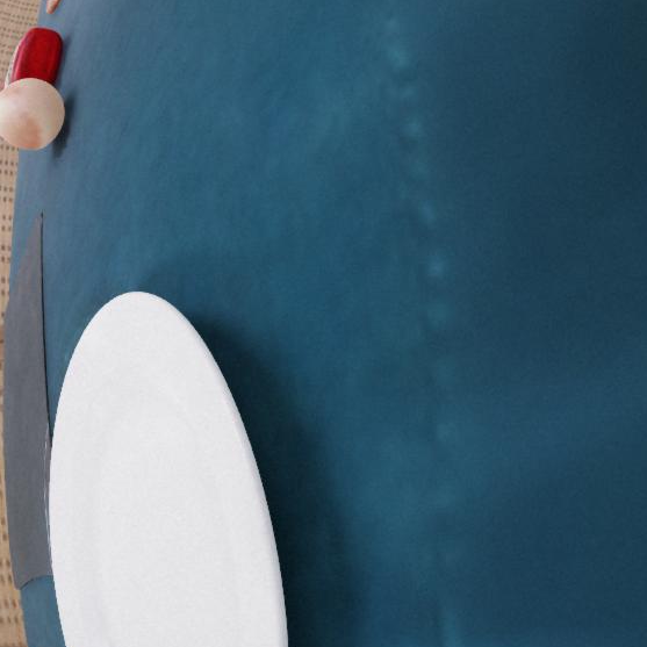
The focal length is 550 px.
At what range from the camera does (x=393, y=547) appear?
10.8cm

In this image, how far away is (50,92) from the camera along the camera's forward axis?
36.2 centimetres

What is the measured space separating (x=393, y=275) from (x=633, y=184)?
0.055 meters

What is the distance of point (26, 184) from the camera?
50.8cm

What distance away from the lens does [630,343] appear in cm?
7.7

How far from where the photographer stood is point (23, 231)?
1.584ft

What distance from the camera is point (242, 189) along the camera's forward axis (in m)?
0.167

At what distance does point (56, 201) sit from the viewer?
37.4cm

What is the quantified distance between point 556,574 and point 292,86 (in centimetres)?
14.0

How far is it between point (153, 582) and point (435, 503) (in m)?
0.128

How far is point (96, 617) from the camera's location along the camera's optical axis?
0.215 metres

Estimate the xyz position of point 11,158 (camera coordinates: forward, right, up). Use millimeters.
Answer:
(879, -574, 326)

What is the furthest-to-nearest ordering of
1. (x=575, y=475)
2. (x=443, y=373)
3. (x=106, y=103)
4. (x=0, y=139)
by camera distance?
(x=0, y=139) > (x=106, y=103) > (x=443, y=373) > (x=575, y=475)

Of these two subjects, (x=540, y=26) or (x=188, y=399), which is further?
(x=188, y=399)

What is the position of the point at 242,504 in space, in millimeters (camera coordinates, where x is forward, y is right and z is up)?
(117, -18, -41)

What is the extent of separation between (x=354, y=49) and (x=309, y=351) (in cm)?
8.0

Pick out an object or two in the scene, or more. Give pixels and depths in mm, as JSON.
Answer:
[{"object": "dark gray cloth", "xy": [22, 302], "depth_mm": 437}, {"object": "white round plate", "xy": [202, 544], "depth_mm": 154}]

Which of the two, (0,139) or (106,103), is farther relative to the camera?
(0,139)
